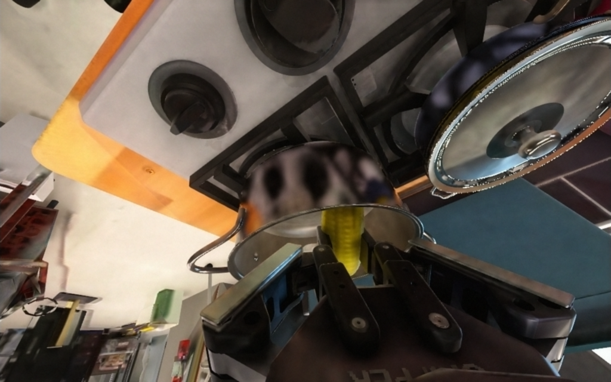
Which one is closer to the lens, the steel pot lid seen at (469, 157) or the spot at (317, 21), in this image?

spot at (317, 21)

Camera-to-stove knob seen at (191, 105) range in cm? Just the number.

11.3

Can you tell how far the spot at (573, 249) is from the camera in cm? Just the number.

14.0

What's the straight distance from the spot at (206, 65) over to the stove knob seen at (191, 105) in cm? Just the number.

2.5

